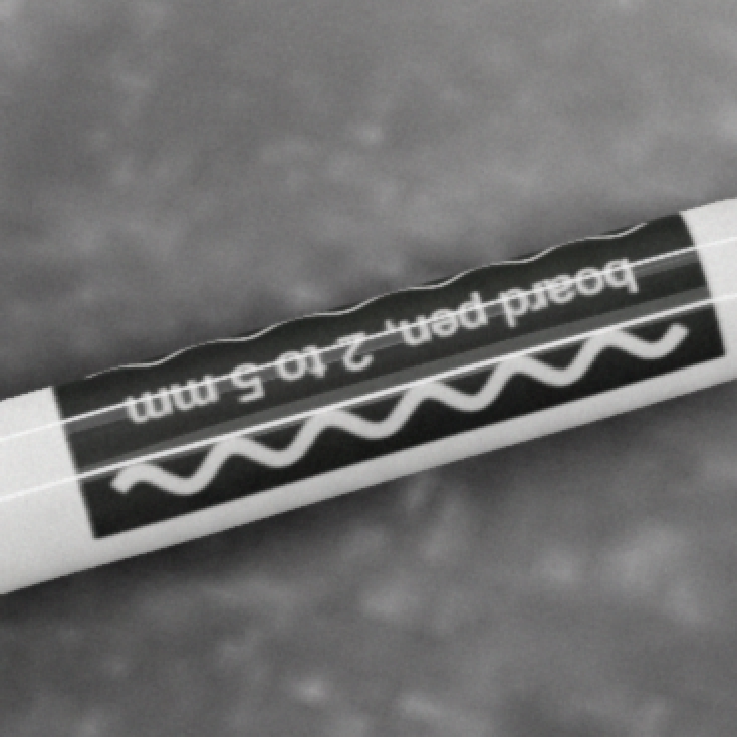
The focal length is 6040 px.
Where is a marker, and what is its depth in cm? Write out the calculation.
Position in the image: (709, 314)
Endpoints: (375, 297), (424, 469)
Apparent size = sqrt((424 - 375)^2 + (469 - 297)^2) = 179 px
Real size: about 1.7 cm
Depth = focal length * real size / apparent size = 6040 * 1.7 / 179 = 57.4 cm
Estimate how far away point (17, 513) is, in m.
0.579
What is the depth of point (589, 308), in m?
0.586
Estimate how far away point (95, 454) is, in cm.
58.0
